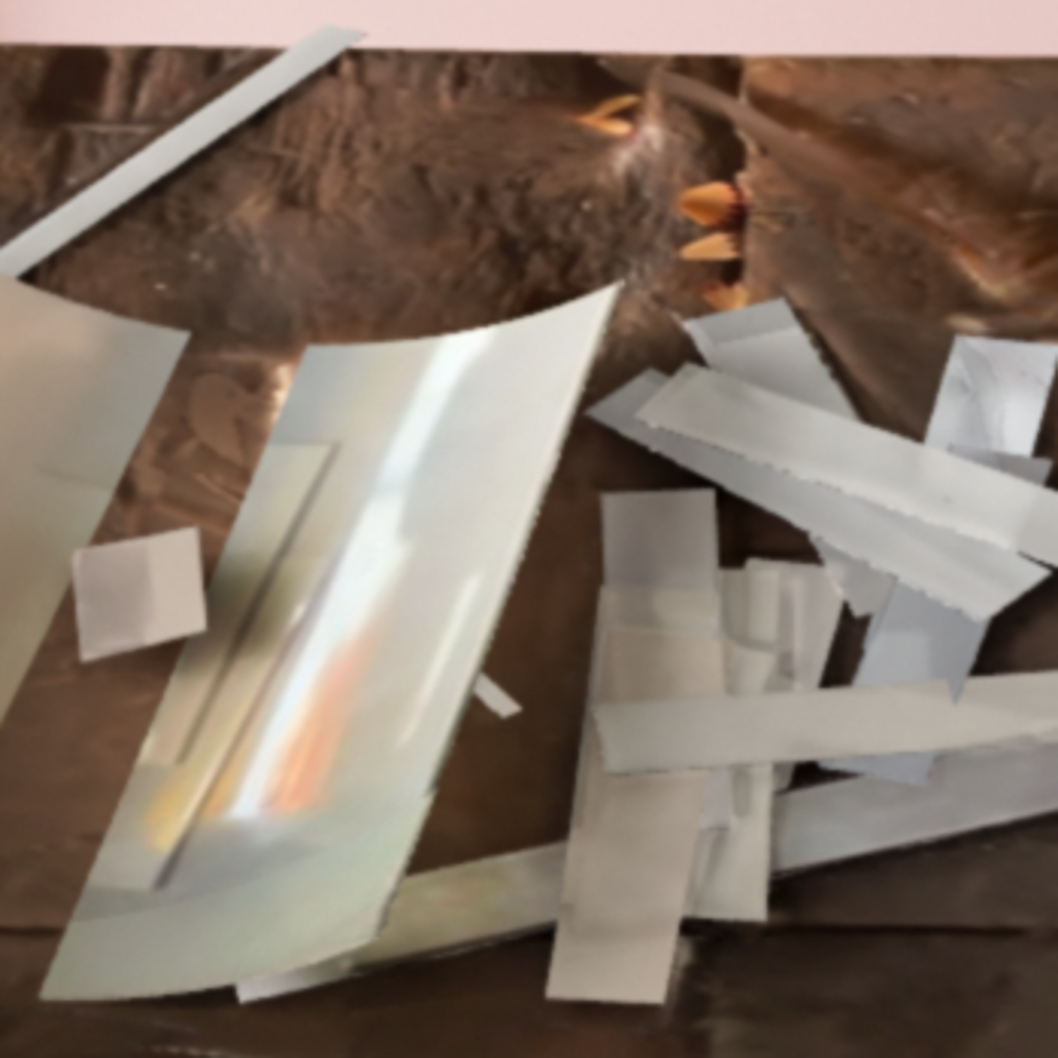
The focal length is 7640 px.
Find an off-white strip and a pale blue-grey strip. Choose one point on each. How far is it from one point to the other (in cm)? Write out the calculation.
Off-white strip: pixel (607, 847), depth ≈ 157.2 cm
Pale blue-grey strip: pixel (892, 653), depth ≈ 162.5 cm
Offset in the image plane ≈ 7.2 cm
Depth offset = 162.5 - 157.2 = 5.3 cm
Total distance = √(offset in the image plane² + depth offset²) = √(7.2² + 5.3²) = 8.9 cm
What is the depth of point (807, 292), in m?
1.735
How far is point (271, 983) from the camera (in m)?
1.544
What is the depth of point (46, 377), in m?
1.706
